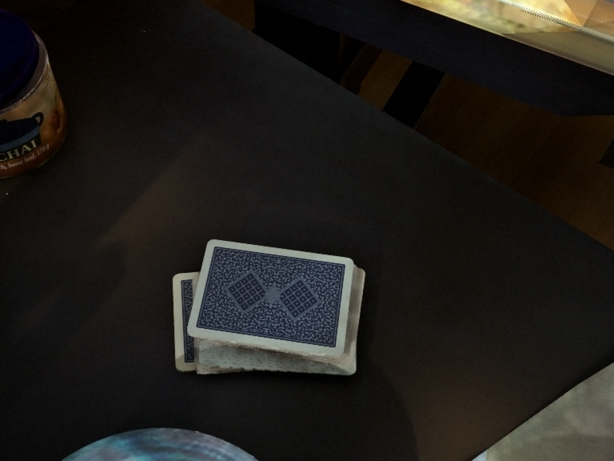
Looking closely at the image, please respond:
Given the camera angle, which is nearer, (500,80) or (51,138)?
(51,138)

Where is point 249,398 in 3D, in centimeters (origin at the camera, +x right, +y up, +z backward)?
(-3.2, -9.4, -41.7)

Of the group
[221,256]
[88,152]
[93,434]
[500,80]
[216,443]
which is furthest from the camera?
[500,80]

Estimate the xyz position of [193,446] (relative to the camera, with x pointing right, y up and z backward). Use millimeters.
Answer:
(-54, -103, -355)

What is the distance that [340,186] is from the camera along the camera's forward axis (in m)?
0.497

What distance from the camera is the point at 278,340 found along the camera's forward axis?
416 millimetres

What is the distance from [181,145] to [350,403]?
0.691 feet

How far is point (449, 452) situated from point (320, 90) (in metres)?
0.267

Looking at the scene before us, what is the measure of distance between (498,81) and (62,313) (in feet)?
1.224

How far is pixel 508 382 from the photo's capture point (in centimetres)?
42.9

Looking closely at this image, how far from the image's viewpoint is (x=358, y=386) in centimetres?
42.4

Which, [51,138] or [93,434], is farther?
[51,138]

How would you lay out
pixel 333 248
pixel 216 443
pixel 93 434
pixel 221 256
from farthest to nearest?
pixel 333 248 → pixel 221 256 → pixel 93 434 → pixel 216 443

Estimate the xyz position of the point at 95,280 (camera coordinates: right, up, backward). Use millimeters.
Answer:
(-129, -30, -452)

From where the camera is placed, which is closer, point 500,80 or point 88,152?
point 88,152

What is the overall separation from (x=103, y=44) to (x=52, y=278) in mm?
200

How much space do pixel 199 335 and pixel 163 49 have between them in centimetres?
24.6

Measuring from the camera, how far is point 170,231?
1.553ft

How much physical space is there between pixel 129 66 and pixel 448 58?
0.250 metres

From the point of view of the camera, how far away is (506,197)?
49.8 cm

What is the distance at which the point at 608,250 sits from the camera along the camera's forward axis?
1.573ft

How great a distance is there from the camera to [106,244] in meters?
0.466

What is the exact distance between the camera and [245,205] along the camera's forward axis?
1.596ft
